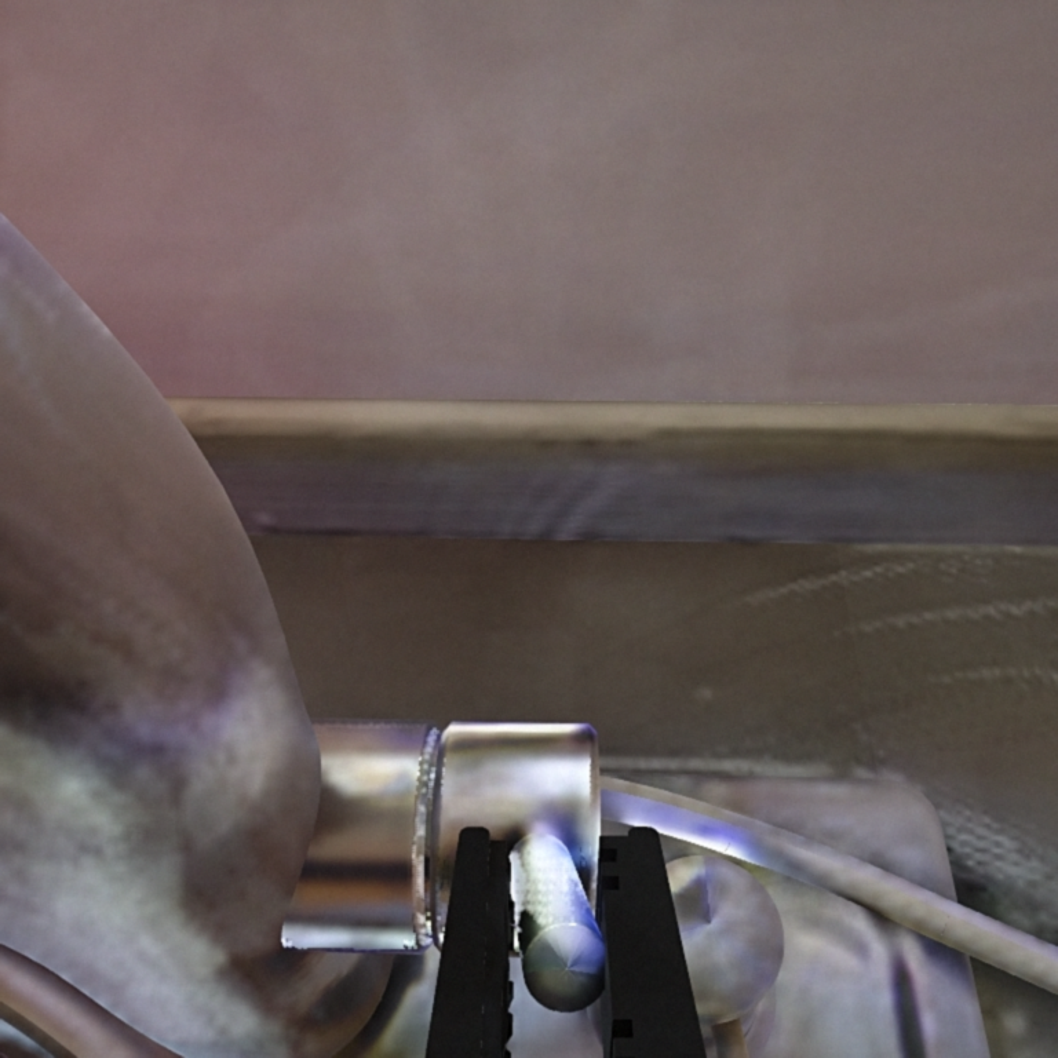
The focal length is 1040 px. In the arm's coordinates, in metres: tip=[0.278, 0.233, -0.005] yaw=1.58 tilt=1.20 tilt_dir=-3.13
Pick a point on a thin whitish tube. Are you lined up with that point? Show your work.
Thin whitish tube: at (887, 898)
Going straight down, the gripper lands at: (557, 881)
Offset right in the picture ≈ 0.076 m
Offset up in the picture ≈ 0.026 m
Picture right, in the arm's axes = (cos(yaw), sin(yaw)) = (cos(1.58), sin(1.58)) = (-0.009, 1.000)
Picture up, in the arm's axes = (-sin(yaw), cos(yaw)) = (-1.000, -0.009)
Move = offset right · picture right + offset up · picture up = 0.076 · (-0.009, 1.000) + 0.026 · (-1.000, -0.009) = (-0.027, 0.076) m
New position = tip + move = (0.278, 0.233) + (-0.027, 0.076) = (0.251, 0.309) m
Length of the move = √((-0.027)² + 0.076²) = 0.081 m
Lined up (within 0.02 m)? 0.081 ≥ 0.02, so no
